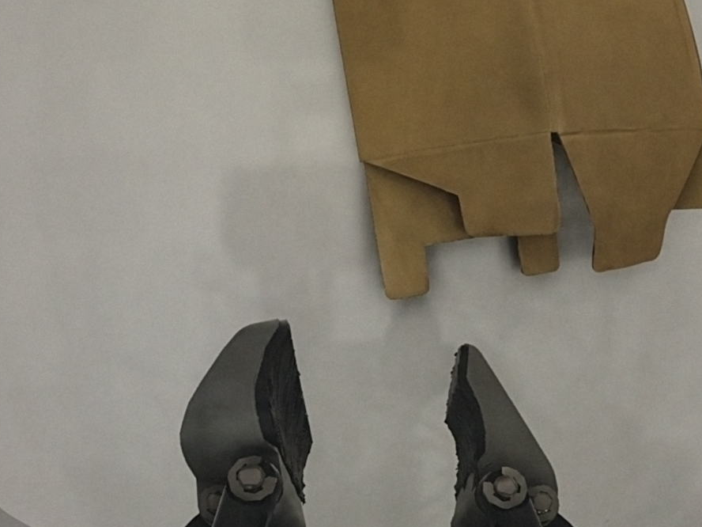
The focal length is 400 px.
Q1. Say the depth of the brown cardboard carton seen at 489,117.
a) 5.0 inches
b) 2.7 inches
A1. a

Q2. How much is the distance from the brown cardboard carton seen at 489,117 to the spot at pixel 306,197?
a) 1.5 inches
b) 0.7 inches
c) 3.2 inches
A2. c

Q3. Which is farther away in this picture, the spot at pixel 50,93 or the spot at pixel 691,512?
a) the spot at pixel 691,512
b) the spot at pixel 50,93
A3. a

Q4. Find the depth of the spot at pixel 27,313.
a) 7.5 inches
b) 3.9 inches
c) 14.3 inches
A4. a

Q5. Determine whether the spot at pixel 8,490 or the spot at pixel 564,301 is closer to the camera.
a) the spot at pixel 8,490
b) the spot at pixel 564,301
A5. b

